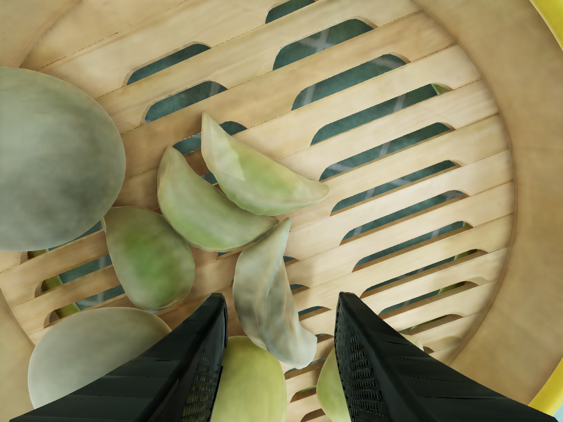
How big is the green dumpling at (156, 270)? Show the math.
Actual size ≈ 4.0 cm
Opposite edges: (135, 206), (168, 307)
Size in the image = √((168 − 135)² + (307 − 206)²) = 106 px
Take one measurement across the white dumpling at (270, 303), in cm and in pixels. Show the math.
Actual size ≈ 4.3 cm
Opposite edges: (257, 240), (284, 363)
Size in the image = √((284 − 257)² + (363 − 240)²) = 126 px
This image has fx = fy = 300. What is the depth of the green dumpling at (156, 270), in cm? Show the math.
Distance from the camera = focal length × actual size / size in the image = 300 × 4.0 / 106 = 11.3 cm
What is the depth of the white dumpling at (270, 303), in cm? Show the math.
Distance from the camera = focal length × actual size / size in the image = 300 × 4.3 / 126 = 10.2 cm
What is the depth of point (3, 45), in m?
0.089
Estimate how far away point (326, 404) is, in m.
0.127
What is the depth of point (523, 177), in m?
0.114
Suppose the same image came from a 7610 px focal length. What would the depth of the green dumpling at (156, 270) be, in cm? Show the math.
Distance from the camera = focal length × actual size / size in the image = 7610 × 4.0 / 106 = 287.2 cm
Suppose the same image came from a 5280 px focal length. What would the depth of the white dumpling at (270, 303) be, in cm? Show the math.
Distance from the camera = focal length × actual size / size in the image = 5280 × 4.3 / 126 = 180.2 cm
